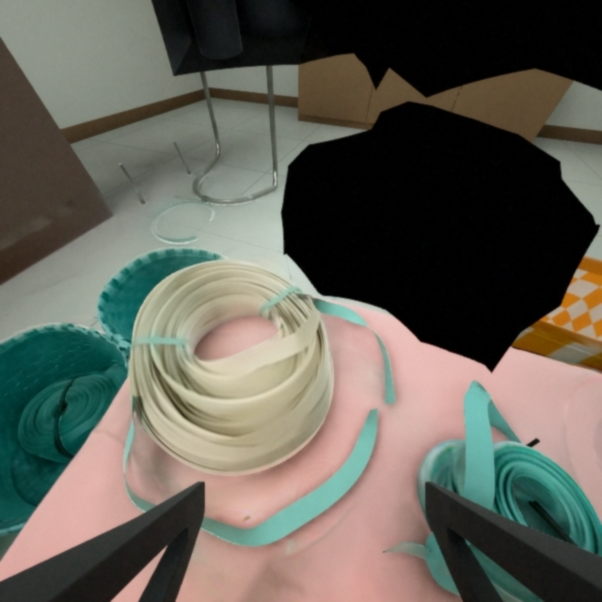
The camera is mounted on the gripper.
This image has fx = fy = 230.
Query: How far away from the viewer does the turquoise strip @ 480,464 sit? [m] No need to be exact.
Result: 0.15 m.
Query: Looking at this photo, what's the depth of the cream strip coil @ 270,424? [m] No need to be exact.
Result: 0.16 m.
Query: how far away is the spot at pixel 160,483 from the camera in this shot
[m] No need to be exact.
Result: 0.20 m.
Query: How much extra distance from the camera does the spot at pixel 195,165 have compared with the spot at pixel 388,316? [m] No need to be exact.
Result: 1.03 m.
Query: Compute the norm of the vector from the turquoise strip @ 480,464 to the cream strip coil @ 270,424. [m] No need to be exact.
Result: 0.14 m.
